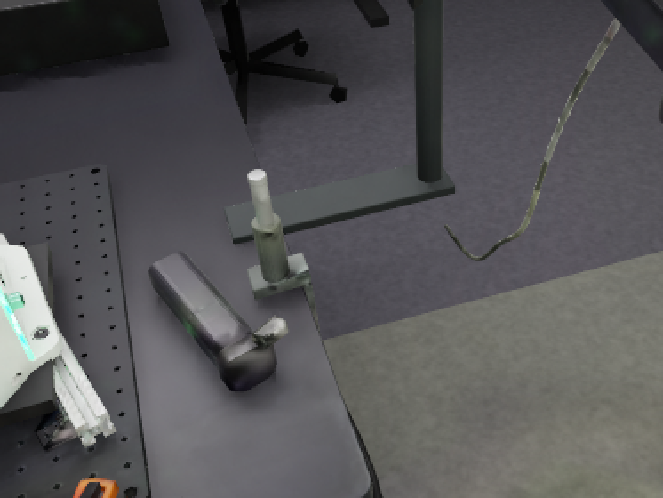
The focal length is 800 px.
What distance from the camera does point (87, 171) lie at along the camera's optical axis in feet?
3.06

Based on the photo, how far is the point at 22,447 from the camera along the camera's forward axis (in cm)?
65.7

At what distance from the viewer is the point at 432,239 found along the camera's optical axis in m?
2.04

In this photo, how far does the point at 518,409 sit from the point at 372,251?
600 mm

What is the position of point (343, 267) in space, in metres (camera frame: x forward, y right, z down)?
(1.997, 0.035, 0.047)

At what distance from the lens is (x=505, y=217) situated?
2079 mm

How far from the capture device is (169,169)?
945mm

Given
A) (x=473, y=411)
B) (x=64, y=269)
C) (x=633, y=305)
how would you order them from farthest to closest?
1. (x=633, y=305)
2. (x=473, y=411)
3. (x=64, y=269)

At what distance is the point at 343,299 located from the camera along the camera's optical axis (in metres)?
1.91

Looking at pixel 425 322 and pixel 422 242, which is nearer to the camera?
pixel 425 322

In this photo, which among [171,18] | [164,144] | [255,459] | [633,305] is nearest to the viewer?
[255,459]

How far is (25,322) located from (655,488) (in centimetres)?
118.9

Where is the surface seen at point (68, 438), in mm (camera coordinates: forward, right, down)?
(653, -202, 148)

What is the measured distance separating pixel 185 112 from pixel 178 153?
9.0 centimetres

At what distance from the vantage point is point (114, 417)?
669 millimetres

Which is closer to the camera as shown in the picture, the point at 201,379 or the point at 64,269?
the point at 201,379

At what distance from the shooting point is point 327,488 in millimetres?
610

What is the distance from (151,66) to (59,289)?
0.45 meters

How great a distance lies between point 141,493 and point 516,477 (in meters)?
1.04

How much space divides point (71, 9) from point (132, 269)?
46.3 centimetres

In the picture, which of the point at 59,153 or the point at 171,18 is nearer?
the point at 59,153

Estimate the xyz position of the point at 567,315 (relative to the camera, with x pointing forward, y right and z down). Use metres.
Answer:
(1.789, 0.543, 0.153)

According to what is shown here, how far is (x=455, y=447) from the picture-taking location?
1559 mm
